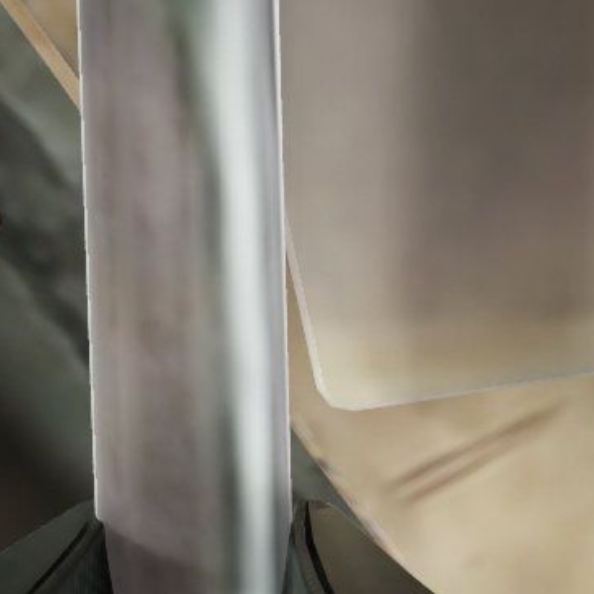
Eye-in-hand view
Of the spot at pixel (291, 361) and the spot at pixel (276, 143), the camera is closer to the spot at pixel (276, 143).
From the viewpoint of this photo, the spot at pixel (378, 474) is 160 millimeters away.
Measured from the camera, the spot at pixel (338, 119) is 118 millimeters away.
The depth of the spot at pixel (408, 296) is 127 millimeters.
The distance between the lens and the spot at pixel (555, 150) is 122 millimeters.
